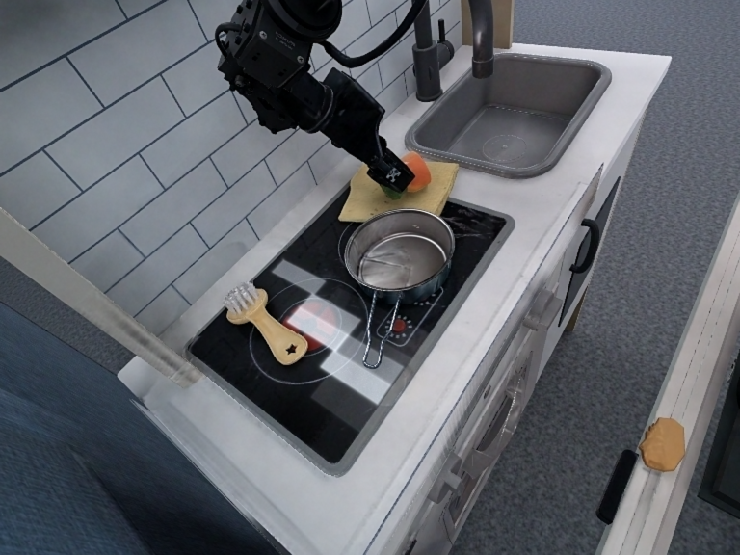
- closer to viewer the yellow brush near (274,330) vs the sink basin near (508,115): the yellow brush
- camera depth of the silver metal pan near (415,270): 378 mm
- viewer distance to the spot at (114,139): 307 mm
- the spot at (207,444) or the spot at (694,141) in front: the spot at (207,444)
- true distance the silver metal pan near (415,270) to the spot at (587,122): 276 mm
